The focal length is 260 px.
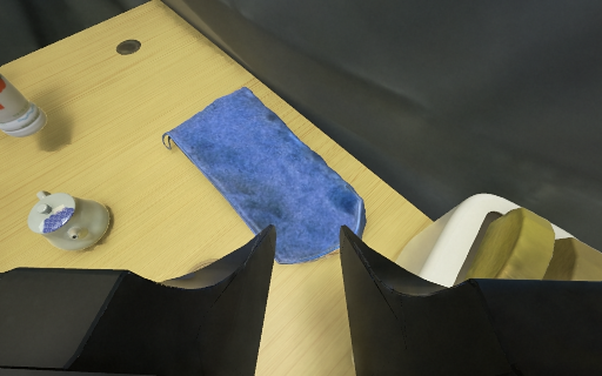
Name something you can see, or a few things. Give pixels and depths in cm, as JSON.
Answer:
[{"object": "white teapot lid", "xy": [62, 207], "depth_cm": 37.3}, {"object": "folded blue towel", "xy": [303, 188], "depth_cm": 43.2}]

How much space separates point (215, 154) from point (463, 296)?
476 mm

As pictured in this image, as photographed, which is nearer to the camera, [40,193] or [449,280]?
[449,280]

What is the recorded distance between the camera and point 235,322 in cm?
8.2

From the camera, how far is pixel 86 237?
1.308 ft

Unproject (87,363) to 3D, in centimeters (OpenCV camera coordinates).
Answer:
(-2.5, 2.0, 3.0)

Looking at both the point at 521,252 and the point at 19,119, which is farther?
the point at 19,119

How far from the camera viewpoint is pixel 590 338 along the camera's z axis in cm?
2.7

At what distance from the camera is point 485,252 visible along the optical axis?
23.9 cm

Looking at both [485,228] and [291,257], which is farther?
[291,257]

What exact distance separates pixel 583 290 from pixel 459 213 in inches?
10.66

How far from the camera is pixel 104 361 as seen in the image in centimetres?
3.2

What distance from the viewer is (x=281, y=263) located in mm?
404

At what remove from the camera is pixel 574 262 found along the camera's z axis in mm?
196

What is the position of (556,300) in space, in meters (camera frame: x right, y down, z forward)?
(0.029, 0.013, 0.030)

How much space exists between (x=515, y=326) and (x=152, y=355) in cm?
5.0

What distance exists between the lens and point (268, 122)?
19.12 inches

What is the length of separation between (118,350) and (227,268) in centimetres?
5.0
